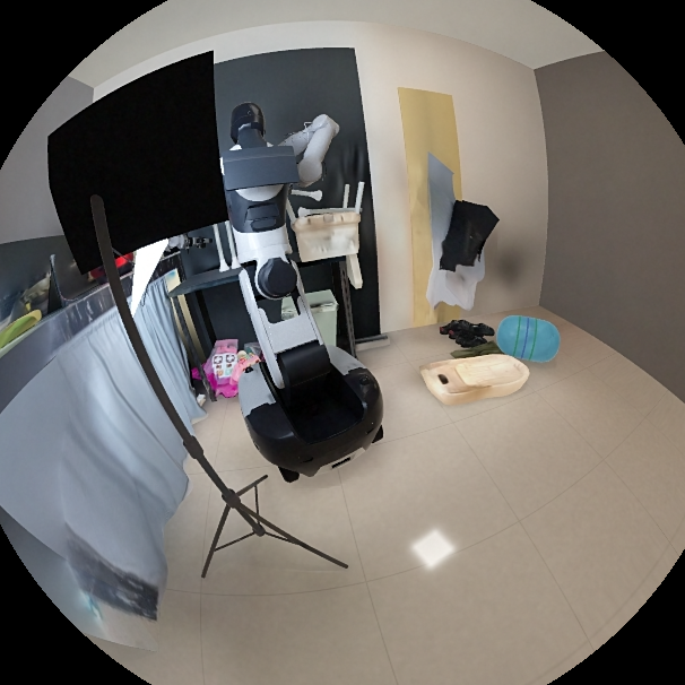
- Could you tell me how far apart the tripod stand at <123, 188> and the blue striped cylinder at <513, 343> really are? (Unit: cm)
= 201.0
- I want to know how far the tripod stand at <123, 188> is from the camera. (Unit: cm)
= 29.7
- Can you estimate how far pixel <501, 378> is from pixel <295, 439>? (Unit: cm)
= 124.7
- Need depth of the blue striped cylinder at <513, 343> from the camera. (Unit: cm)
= 157.4
